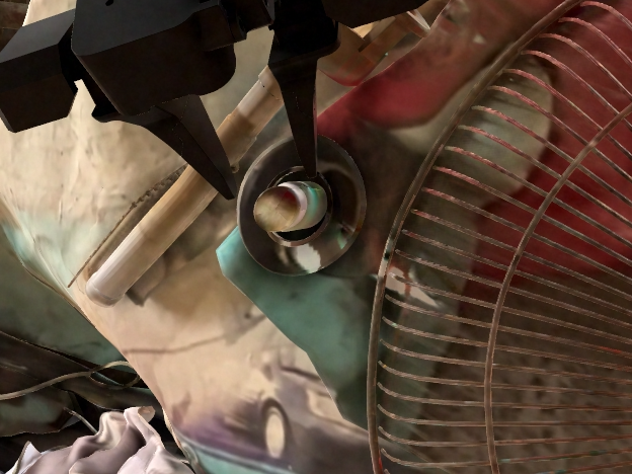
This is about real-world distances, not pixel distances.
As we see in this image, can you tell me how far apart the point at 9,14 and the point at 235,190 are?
36.2 cm

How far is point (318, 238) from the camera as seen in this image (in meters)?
0.440

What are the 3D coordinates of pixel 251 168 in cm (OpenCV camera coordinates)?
(-3.4, -3.5, 44.5)

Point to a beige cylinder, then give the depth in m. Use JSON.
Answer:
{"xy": [180, 198], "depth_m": 0.473}

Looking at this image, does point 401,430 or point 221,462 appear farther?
point 221,462

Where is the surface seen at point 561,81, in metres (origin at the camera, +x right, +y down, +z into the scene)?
(0.120, -0.076, 0.427)

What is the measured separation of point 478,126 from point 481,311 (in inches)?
3.76

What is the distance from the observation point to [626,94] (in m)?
0.367

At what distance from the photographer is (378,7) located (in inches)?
12.82

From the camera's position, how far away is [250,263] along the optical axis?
1.514ft

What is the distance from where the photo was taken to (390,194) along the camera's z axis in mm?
447

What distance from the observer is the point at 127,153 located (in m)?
0.515

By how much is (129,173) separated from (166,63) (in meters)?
0.237

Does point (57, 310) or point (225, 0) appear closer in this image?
point (225, 0)

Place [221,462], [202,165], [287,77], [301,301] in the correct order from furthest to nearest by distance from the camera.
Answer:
[221,462] → [301,301] → [202,165] → [287,77]

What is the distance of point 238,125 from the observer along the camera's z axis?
456 mm

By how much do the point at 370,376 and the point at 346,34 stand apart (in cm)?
17.1

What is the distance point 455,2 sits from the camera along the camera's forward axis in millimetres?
435
